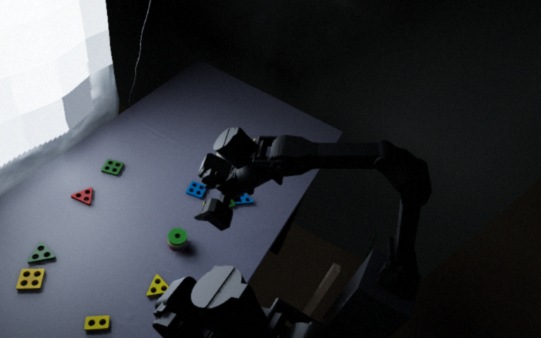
(1) The yellow square seen at 21,279: less than 67 inches from camera? Reply YES or NO.
Solution: YES
(2) does the camera sit more than 100 inches from pixel 214,82
Reply YES or NO.
Solution: NO
(3) What distance separates the green ring seen at 179,236 from the camera? Round it.
Solution: 38 inches
(4) The blue square seen at 192,188 — depth? Round it.
Solution: 43 inches
(5) the depth at the green square seen at 109,160? Round it.
Solution: 43 inches
(6) I want to know how far the yellow triangle seen at 156,277 is from the camera. Round it.
Solution: 36 inches
